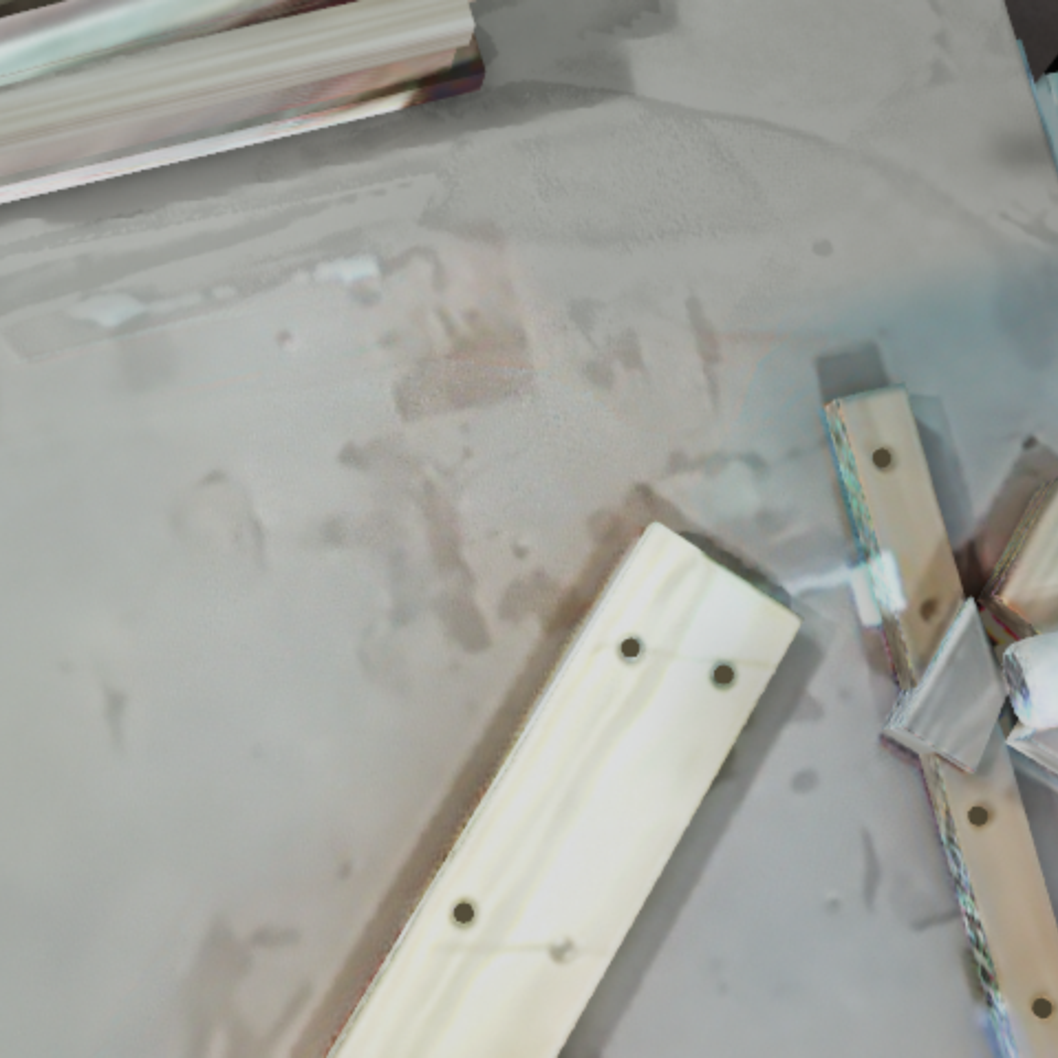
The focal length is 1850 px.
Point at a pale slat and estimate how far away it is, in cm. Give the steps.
Position in the image: (413, 34)
Edges: (165, 44), (181, 111)
Size in pixels = sqrt((181 - 165)**2 + (111 - 44)**2) = 69 px
Actual size ~ 2.3 cm
Distance = focal length * actual size / size in pixels = 1850 * 2.3 / 69 = 61.7 cm
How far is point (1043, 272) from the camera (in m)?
0.701
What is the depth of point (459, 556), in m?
0.665
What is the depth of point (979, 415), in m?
0.690
